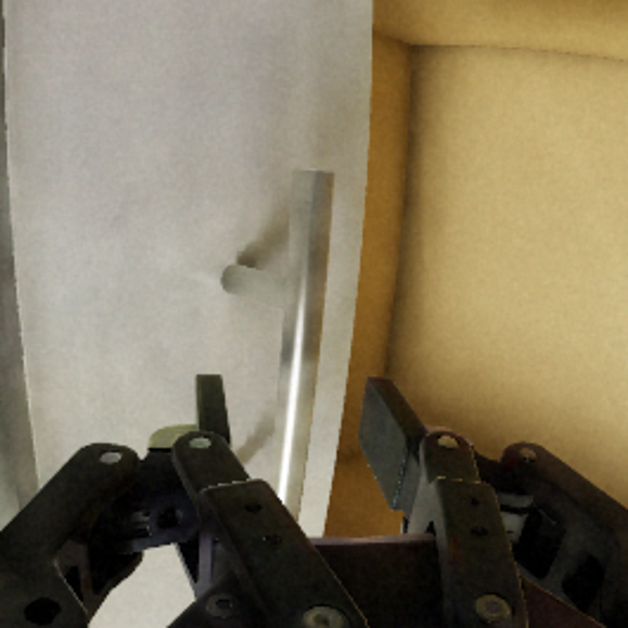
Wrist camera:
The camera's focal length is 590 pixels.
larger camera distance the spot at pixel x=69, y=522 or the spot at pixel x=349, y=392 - the spot at pixel x=349, y=392
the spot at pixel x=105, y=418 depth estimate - 16.2 centimeters
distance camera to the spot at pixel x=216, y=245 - 18.2 centimeters
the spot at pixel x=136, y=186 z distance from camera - 15.3 centimeters
